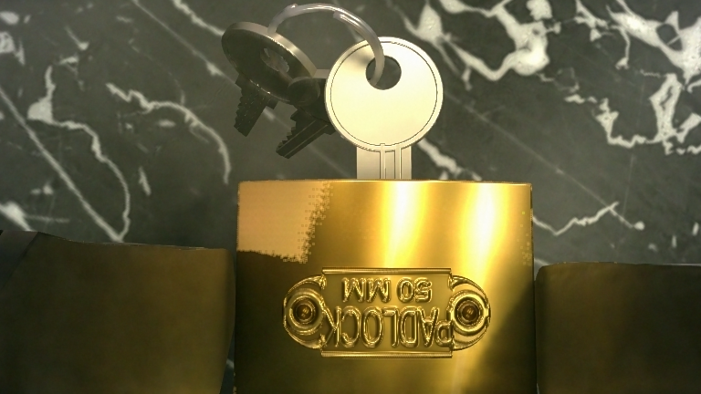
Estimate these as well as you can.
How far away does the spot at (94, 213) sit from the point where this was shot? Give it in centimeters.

17.9 centimeters

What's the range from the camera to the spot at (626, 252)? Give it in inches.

7.9 inches

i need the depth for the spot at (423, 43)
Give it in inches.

7.7 inches

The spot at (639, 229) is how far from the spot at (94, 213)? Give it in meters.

0.151 meters

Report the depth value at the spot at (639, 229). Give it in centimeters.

20.1 centimeters

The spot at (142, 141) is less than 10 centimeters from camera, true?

no

